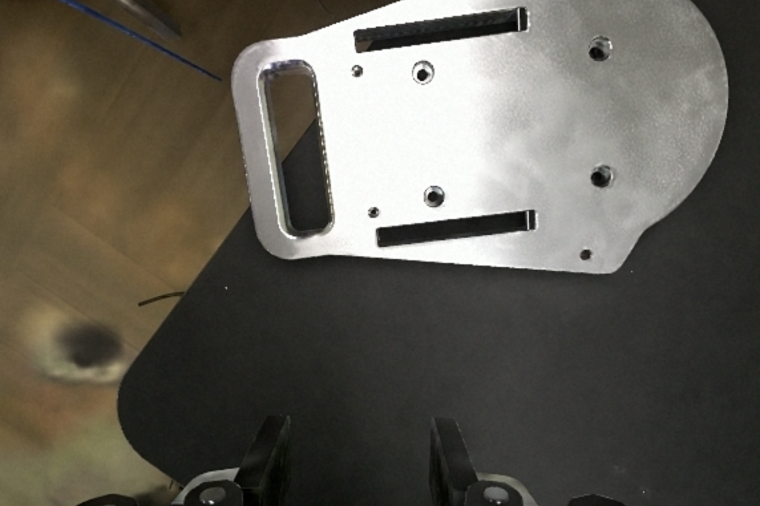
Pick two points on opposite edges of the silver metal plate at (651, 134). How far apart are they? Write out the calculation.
Physical span ≈ 28.4 cm
Edges: (237, 128), (723, 128)
Span in the image = 723 - 237 = 486 px
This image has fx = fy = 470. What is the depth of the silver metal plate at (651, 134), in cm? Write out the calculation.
Distance = focal length * physical span / span in the image = 470 * 28.4 / 486 = 27.5 cm
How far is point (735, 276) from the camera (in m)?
0.31
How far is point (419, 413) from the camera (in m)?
0.34
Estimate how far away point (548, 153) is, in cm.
27.8
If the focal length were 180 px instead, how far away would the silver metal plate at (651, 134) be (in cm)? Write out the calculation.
Distance = focal length * physical span / span in the image = 180 * 28.4 / 486 = 10.5 cm
